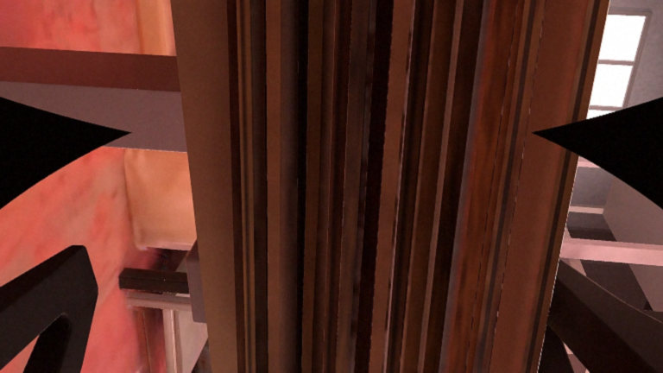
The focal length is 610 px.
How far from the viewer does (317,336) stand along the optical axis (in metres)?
0.158

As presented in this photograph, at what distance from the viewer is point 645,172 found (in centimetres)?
1.6

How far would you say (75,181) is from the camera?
1.541 meters

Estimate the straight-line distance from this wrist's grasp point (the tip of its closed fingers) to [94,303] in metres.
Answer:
0.046

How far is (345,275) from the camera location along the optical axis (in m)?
0.121

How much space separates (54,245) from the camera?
1.467 metres

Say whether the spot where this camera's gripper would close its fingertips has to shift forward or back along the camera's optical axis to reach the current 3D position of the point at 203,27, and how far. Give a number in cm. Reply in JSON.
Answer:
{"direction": "forward", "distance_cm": 3.3}

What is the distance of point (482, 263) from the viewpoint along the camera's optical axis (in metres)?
0.104

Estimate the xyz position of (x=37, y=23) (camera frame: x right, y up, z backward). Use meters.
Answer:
(-0.638, 0.353, -1.331)

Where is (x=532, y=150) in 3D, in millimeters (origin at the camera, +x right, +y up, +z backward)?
(34, 6, -105)

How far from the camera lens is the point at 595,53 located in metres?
0.081

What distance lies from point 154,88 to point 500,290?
39.8 cm

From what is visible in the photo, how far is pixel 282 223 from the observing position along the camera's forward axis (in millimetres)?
135

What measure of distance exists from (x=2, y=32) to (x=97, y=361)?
0.952m

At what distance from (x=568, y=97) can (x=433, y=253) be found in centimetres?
4.1

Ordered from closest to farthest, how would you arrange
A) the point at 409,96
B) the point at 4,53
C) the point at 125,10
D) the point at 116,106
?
the point at 409,96 → the point at 116,106 → the point at 4,53 → the point at 125,10

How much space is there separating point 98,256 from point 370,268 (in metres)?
1.707

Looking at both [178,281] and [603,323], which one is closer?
[603,323]

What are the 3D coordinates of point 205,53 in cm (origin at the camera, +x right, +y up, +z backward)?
(-3.5, 3.7, -17.0)

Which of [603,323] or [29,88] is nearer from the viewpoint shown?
[603,323]

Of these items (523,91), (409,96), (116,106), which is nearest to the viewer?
(523,91)

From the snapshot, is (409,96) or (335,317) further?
(335,317)

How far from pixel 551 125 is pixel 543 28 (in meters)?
0.021

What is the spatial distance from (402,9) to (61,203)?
1.537 metres

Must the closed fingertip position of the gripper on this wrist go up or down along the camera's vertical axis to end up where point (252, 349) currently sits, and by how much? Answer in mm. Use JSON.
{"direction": "down", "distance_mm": 23}

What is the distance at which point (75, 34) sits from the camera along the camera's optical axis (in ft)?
4.884

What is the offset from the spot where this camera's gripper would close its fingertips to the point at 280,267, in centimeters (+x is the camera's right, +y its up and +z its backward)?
(-0.4, -0.1, -0.4)
